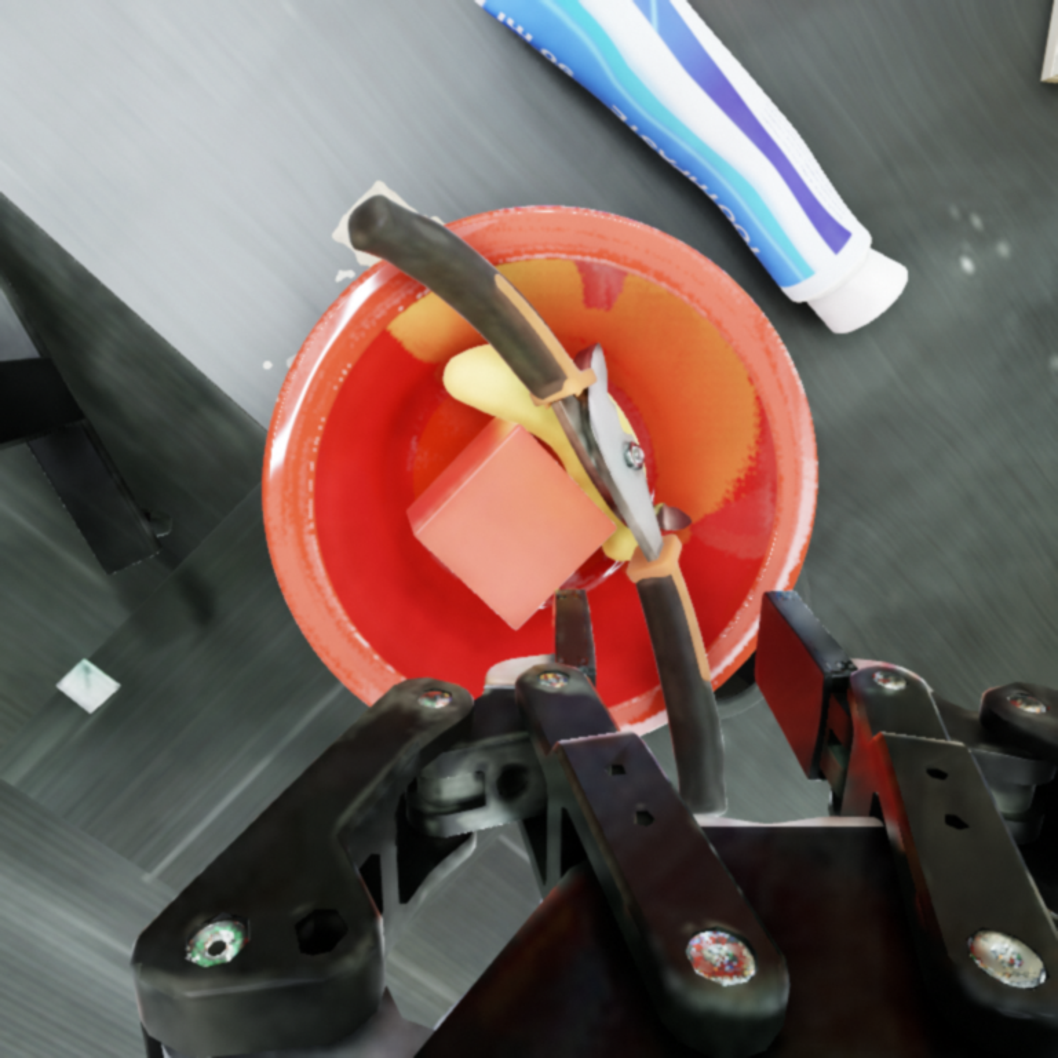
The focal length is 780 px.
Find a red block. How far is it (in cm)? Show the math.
Location: (506, 493)
Endpoints: (455, 574), (561, 467)
Size in the image = √((561 − 455)² + (574 − 467)²) = 151 px
Real size ≈ 4.7 cm
Depth = focal length × real size ÷ size in the image = 780 × 4.7 ÷ 151 = 24.3 cm
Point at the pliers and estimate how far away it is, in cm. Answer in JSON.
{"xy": [675, 670], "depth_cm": 25.3}
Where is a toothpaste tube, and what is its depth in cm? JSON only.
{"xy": [743, 172], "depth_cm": 25.0}
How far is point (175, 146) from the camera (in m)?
0.244
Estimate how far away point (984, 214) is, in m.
0.301
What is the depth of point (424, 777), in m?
0.119
